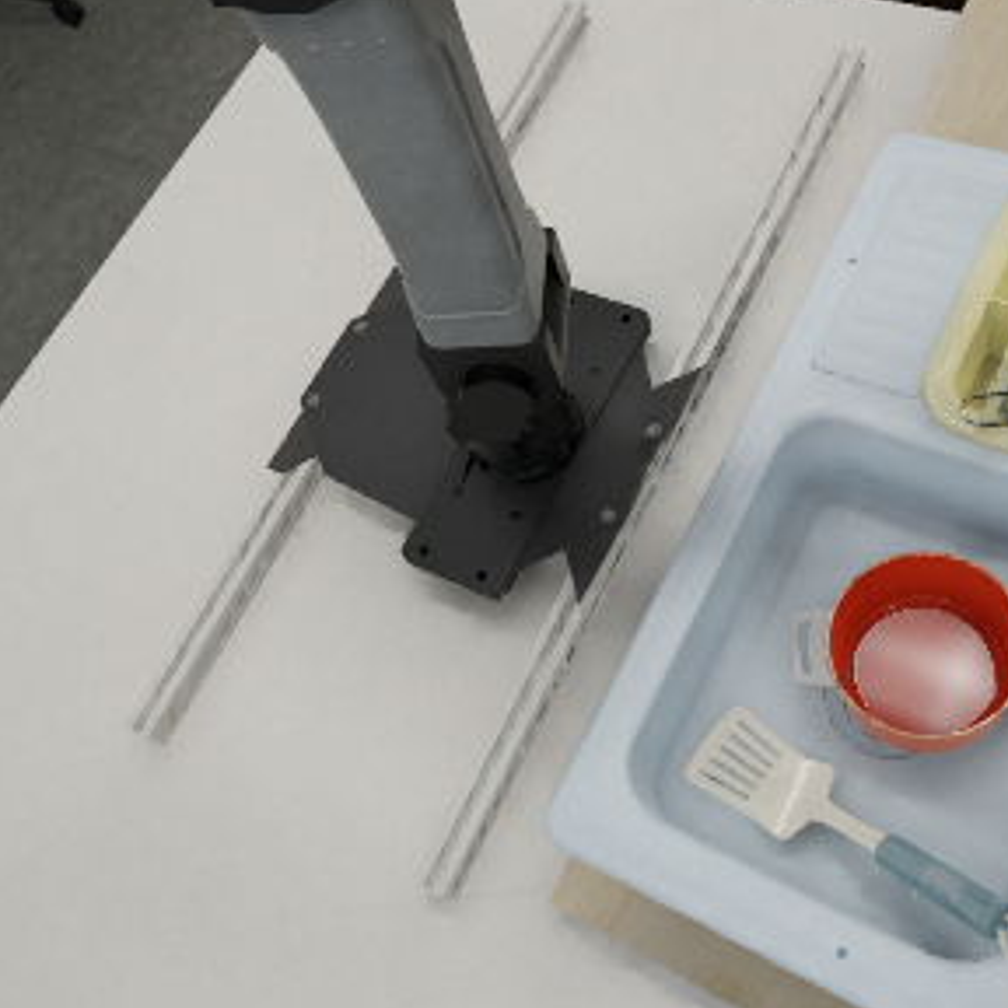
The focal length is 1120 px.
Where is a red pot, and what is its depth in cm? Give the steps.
Location: (915, 691)
Opposite edges: (875, 563), (986, 734)
Size in pixels = sqrt((986 - 875)**2 + (734 - 563)**2) = 204 px
True size ~ 9.0 cm
Distance = focal length * true size / size in pixels = 1120 * 9.0 / 204 = 49.4 cm
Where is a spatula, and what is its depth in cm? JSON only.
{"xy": [981, 908], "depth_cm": 43.1}
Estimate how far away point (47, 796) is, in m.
0.67
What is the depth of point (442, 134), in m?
0.41
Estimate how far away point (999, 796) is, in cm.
50.9
